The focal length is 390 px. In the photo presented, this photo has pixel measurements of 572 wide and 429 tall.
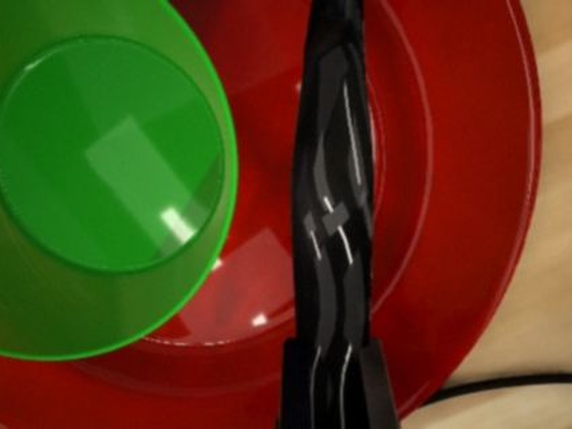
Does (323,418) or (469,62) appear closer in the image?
(323,418)

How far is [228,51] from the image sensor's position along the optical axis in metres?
0.152

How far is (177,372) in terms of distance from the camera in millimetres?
166

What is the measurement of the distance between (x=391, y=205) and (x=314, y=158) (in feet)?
0.266

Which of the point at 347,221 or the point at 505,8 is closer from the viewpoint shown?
the point at 347,221

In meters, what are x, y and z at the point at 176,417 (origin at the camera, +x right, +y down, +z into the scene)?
(-0.045, 0.083, 0.160)

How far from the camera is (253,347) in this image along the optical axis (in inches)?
6.60

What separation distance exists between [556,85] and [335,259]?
13.2 cm

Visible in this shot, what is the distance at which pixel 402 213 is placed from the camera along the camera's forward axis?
150 mm

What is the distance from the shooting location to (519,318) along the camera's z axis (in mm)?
165

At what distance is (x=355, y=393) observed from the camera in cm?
9.7

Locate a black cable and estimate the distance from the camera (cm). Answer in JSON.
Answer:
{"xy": [485, 385], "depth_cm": 16.5}

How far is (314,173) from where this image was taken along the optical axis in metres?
0.083

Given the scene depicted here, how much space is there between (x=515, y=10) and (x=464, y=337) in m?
0.114

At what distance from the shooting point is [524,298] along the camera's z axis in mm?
164

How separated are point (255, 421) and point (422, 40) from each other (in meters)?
0.158

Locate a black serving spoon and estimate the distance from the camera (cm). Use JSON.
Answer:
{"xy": [324, 264], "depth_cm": 8.8}

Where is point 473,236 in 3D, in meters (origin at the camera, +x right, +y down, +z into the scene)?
(0.069, 0.008, 0.140)

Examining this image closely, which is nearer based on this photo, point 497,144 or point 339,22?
point 339,22
